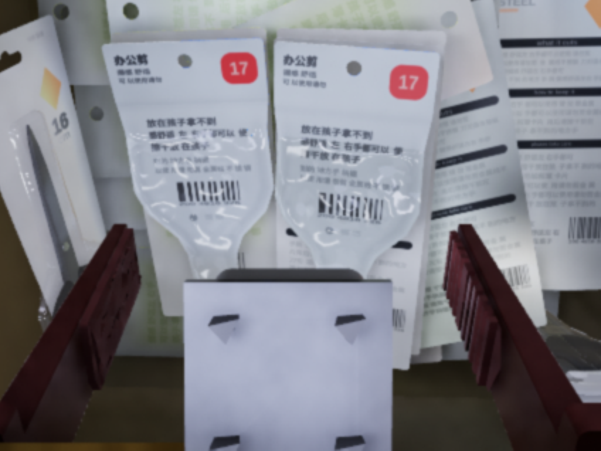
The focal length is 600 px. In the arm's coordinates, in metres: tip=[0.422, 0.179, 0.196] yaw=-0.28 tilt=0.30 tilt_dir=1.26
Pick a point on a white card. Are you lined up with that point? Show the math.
White card: at (60, 230)
Spot straight below the gripper: (292, 175)
Error right in the picture ≈ -0.131 m
Error up in the picture ≈ -0.030 m
Picture right, in the arm's axes = (cos(yaw), sin(yaw)) = (cos(-0.28), sin(-0.28)) = (0.961, -0.276)
Picture up, in the arm's axes = (-sin(yaw), cos(yaw)) = (0.276, 0.961)
Move = error right · picture right + error up · picture up = -0.131 · (0.961, -0.276) + (-0.030) · (0.276, 0.961) = (-0.134, 0.007) m
Goal = tip + move = (0.422, 0.179) + (-0.134, 0.007) = (0.288, 0.186) m
Length of the move = √((-0.134)² + 0.007²) = 0.134 m
Lined up (within 0.02 m)? 0.134 ≥ 0.02, so no
